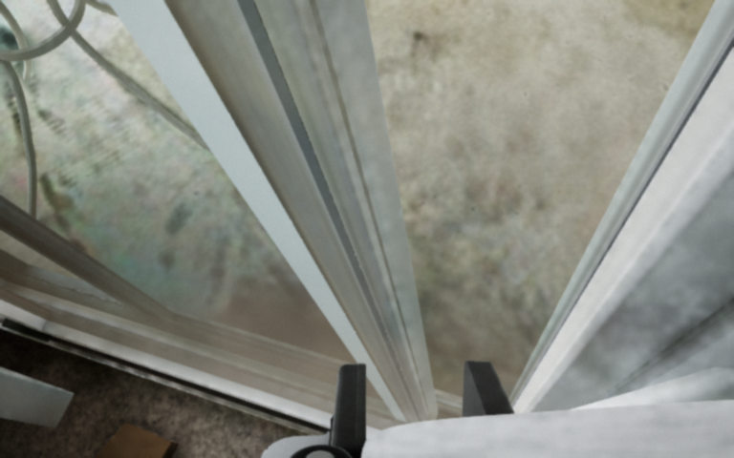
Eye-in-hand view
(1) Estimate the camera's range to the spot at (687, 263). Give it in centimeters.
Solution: Approx. 10.1 cm
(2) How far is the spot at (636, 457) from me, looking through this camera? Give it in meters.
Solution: Approx. 0.060 m
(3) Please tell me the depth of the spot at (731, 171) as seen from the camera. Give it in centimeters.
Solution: Approx. 7.6 cm
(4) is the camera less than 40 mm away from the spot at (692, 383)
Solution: No
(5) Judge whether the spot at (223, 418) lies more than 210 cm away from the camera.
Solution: No
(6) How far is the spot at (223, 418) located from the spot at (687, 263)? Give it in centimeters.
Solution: Approx. 113.0 cm
